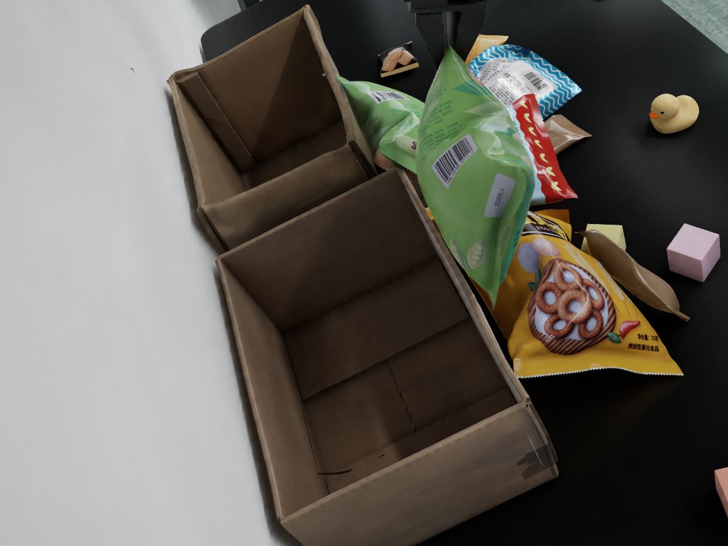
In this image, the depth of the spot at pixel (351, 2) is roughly 1.297 metres.
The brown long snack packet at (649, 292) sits 0.705 metres from the camera.
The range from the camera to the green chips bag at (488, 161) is 0.548 metres.
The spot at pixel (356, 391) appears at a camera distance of 0.822 metres.
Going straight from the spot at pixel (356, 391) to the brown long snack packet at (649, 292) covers 0.305 metres.
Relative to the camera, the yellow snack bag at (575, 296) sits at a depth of 0.677 metres.
